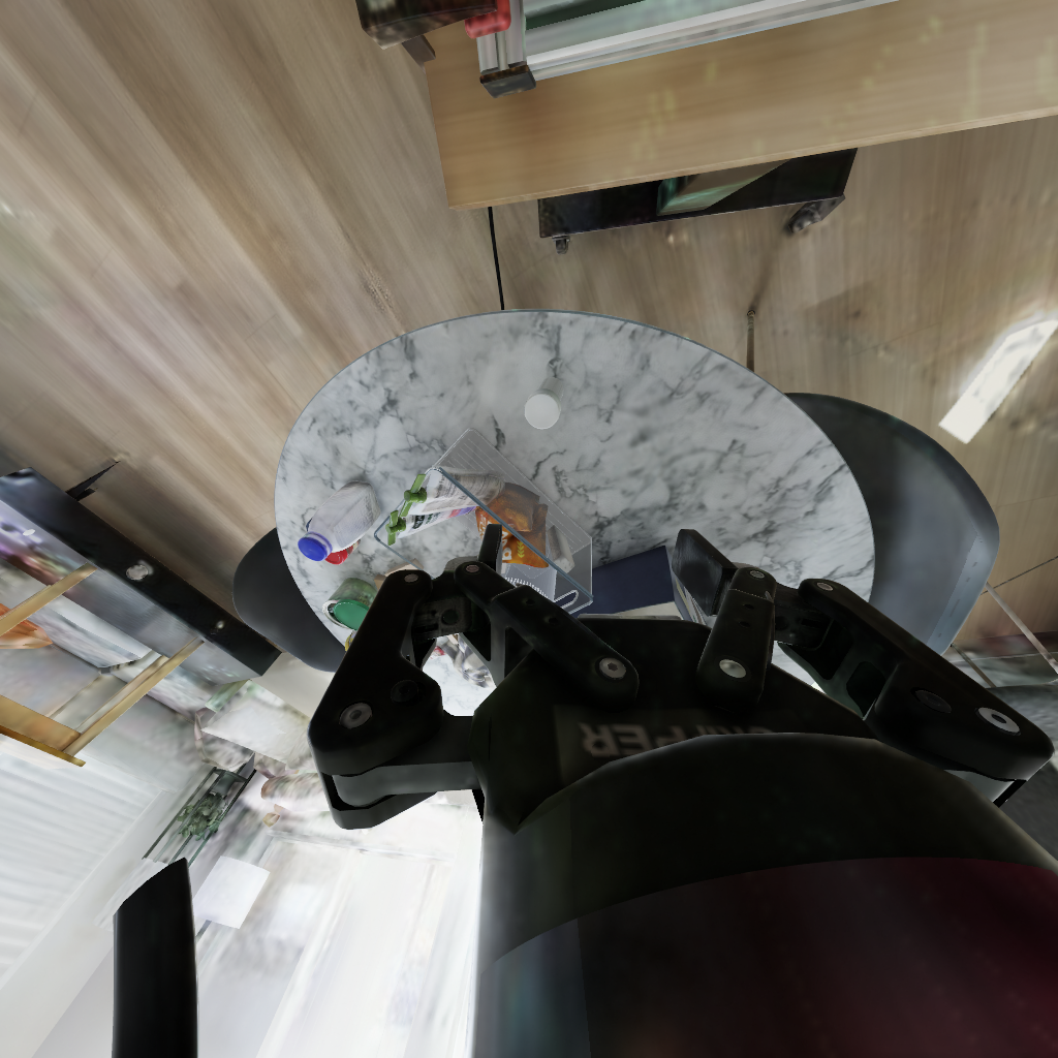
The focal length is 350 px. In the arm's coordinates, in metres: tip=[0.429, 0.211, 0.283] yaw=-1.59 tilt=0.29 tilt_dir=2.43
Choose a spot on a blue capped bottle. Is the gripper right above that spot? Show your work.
Blue capped bottle: pixel (340, 507)
Spot straight below the gripper: (597, 381)
Offset right in the picture ≈ -0.327 m
Offset up in the picture ≈ -0.177 m
Picture right, in the arm's axes = (cos(yaw), sin(yaw)) = (cos(-1.59), sin(-1.59)) = (-0.019, -1.000)
Picture up, in the arm's axes = (-sin(yaw), cos(yaw)) = (1.000, -0.019)
Move = offset right × picture right + offset up × picture up = -0.327 × (-0.019, -1.000) + (-0.177) × (1.000, -0.019) = (-0.171, 0.330) m
Target = tip + move = (0.429, 0.211) + (-0.171, 0.330) = (0.258, 0.541) m
Length of the move = √((-0.171)² + 0.330²) = 0.372 m
Lined up (within 0.02 m)? 0.372 ≥ 0.02, so no
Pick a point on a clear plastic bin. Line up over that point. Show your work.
Clear plastic bin: pixel (534, 531)
Spot straight below the gripper: (597, 381)
Offset right in the picture ≈ -0.050 m
Offset up in the picture ≈ -0.156 m
Picture right, in the arm's axes = (cos(yaw), sin(yaw)) = (cos(-1.59), sin(-1.59)) = (-0.019, -1.000)
Picture up, in the arm's axes = (-sin(yaw), cos(yaw)) = (1.000, -0.019)
Move = offset right × picture right + offset up × picture up = -0.050 × (-0.019, -1.000) + (-0.156) × (1.000, -0.019) = (-0.155, 0.053) m
Target = tip + move = (0.429, 0.211) + (-0.155, 0.053) = (0.274, 0.264) m
Length of the move = √((-0.155)² + 0.053²) = 0.164 m
Lined up already (within 0.02 m)? 0.164 ≥ 0.02, so no
